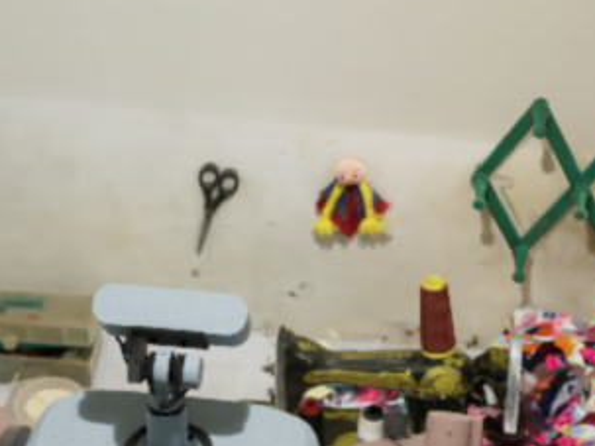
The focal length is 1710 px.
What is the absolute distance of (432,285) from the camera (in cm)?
247.6

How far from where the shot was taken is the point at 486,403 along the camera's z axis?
2.482m

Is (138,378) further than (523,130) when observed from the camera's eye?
No

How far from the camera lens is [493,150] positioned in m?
2.708

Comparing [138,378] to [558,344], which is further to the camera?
[558,344]

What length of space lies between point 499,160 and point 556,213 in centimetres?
13.6

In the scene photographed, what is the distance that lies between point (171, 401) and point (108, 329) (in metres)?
0.097

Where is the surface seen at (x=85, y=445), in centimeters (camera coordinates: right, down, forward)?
(-21.8, 22.8, 174.5)

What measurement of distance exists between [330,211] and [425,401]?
16.15 inches

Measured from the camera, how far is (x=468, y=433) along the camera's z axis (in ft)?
7.007

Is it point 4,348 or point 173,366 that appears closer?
point 173,366

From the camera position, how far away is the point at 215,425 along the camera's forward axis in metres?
1.773

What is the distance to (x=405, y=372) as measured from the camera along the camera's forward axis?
98.21 inches

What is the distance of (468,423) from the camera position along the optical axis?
7.000ft

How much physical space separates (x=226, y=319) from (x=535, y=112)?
1082mm

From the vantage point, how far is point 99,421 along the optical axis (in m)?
1.776

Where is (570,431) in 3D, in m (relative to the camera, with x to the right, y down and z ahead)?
(0.426, 0.325, 2.689)
